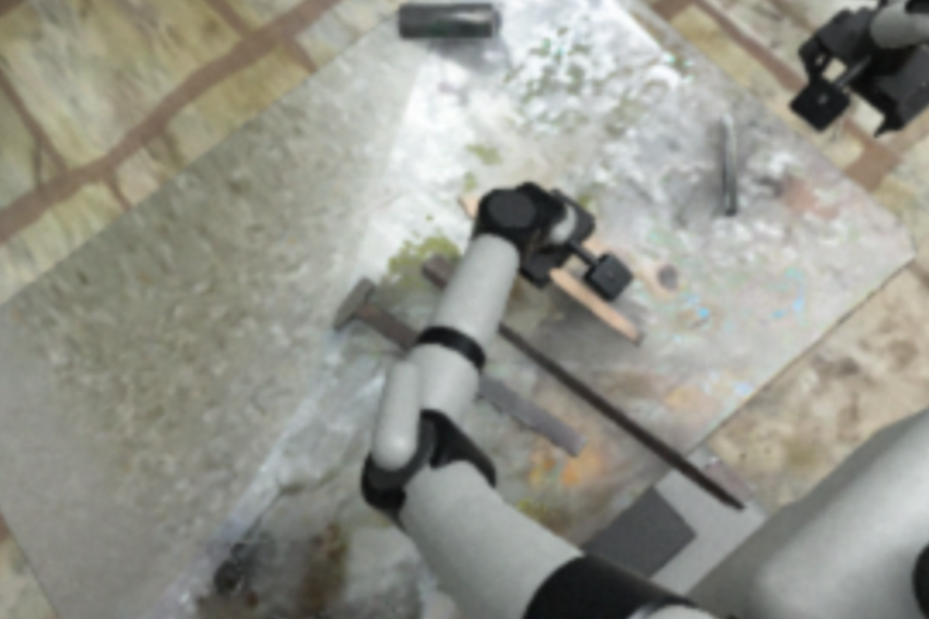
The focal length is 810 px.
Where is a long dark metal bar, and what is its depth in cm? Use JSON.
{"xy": [713, 479], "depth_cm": 91.6}
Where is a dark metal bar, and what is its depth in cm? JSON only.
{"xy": [500, 393], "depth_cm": 98.9}
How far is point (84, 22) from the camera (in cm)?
226.7
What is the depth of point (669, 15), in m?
2.05
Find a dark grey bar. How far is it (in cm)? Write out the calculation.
Pixel: (466, 25)
Opposite edges: (395, 22), (491, 22)
Size in the image = 491 - 395 = 96 px
Physical size ~ 13.6 cm
Depth = focal length * physical size / size in the image = 810 * 13.6 / 96 = 114.8 cm
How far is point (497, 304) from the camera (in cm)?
73.0
